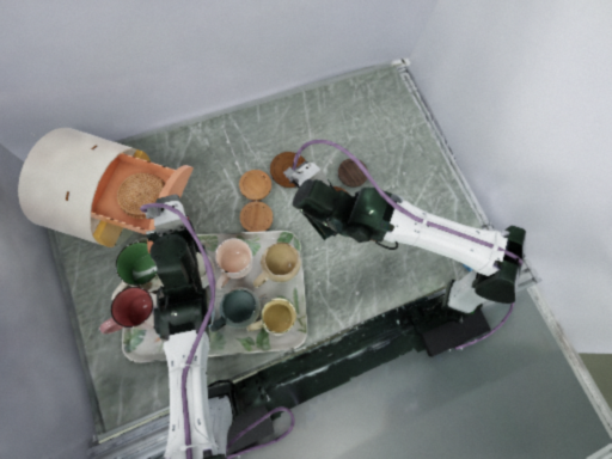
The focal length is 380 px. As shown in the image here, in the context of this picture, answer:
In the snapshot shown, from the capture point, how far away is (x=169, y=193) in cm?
79.7

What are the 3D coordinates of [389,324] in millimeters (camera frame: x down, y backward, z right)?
(250, -1012, 219)

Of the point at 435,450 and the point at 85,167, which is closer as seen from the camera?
the point at 85,167

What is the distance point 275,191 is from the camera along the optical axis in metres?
1.090

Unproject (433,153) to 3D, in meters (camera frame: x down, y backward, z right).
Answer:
(-0.233, -1.180, 0.391)

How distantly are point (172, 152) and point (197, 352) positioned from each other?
2.270 ft

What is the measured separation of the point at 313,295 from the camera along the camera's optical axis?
1015mm

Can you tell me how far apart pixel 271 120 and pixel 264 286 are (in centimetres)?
50.2

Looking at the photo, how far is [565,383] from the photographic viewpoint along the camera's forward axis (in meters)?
1.012

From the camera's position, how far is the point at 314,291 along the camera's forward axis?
1.019 m

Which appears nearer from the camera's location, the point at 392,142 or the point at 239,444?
the point at 239,444

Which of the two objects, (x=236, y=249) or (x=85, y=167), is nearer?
(x=85, y=167)

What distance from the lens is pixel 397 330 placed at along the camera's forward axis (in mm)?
1009

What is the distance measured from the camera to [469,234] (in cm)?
59.9

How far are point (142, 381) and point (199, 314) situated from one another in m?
0.440

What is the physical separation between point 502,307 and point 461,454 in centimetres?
38.9

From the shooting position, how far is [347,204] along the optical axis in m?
0.665
